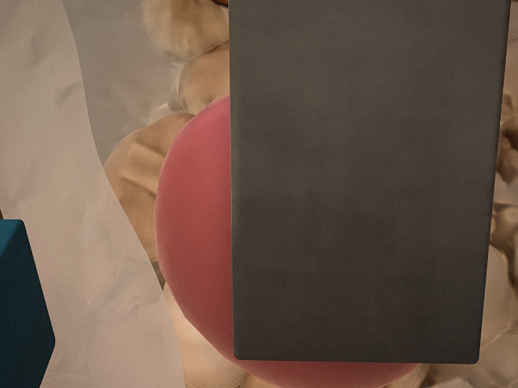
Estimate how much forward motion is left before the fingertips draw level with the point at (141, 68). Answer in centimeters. 26.5 cm ahead.
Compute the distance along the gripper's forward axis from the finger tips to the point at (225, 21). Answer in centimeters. 25.2 cm.
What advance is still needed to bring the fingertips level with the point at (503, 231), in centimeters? About 15.3 cm.
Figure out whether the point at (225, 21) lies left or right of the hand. I'm going with left.
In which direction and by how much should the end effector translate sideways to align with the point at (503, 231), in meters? Roughly 0.092 m to the right for the point at (503, 231).
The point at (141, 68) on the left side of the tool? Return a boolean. True
